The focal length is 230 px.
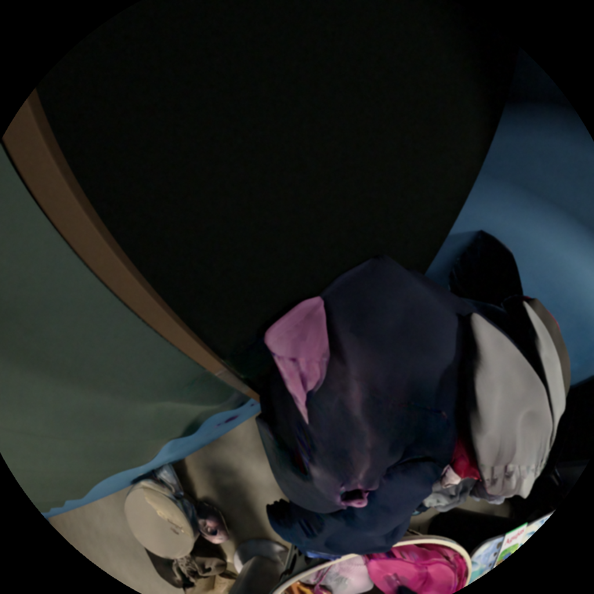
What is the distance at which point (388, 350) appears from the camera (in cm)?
25.8

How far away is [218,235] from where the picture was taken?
138 mm

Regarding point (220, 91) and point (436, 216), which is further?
point (436, 216)

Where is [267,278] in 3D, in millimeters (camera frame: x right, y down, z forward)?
(-26, -17, 205)

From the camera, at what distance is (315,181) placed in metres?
0.156

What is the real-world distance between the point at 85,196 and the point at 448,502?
0.593 m

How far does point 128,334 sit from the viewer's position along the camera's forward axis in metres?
0.125

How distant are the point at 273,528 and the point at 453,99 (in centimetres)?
74.1

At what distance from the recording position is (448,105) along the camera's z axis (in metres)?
0.168

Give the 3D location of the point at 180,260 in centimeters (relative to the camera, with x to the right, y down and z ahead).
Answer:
(-7.3, -2.3, 13.1)

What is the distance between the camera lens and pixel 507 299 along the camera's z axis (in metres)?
0.435

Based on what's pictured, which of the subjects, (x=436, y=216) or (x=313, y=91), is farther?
(x=436, y=216)

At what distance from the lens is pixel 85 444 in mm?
184

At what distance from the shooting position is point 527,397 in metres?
0.175

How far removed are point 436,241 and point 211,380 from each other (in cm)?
69.0

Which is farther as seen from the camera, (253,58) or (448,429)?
(448,429)

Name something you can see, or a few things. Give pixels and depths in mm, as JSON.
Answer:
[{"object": "light grey garment", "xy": [535, 332], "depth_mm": 235}, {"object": "pink cloth", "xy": [289, 336], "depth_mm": 275}, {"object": "pale grey cloth", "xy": [495, 406], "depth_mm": 179}]

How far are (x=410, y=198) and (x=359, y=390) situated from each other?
10.42 inches
